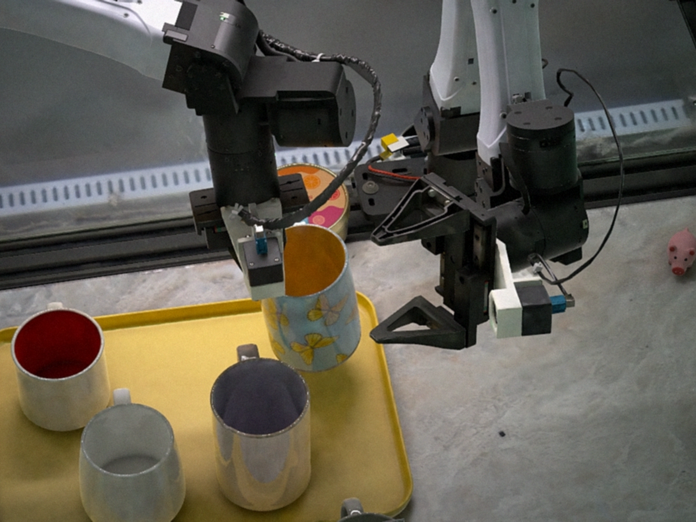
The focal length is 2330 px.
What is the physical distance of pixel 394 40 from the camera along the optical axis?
8.097 feet

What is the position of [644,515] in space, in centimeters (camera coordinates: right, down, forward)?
(26.3, 22.6, 207.2)

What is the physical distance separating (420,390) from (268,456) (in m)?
0.217

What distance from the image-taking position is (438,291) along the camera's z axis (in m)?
1.971

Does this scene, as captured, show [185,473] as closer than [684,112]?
Yes

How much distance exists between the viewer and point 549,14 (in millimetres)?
2493

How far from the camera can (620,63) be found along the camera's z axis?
244.4 cm

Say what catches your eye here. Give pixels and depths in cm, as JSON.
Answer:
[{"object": "white mug", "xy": [153, 483], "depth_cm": 200.0}, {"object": "small pig", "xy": [678, 247], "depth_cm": 224.2}]

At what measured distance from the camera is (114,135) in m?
2.376

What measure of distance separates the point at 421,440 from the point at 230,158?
0.337 meters

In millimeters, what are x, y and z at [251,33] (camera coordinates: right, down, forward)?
(-80, -189, 1931)

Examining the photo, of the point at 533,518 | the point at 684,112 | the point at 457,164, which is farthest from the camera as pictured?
the point at 684,112

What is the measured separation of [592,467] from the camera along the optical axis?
210.6cm

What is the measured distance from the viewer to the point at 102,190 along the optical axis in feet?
7.631

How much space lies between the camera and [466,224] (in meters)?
1.867

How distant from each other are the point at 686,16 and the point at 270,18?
446 mm

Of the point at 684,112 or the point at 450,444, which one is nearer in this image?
the point at 450,444

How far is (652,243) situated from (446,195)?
46.1 cm
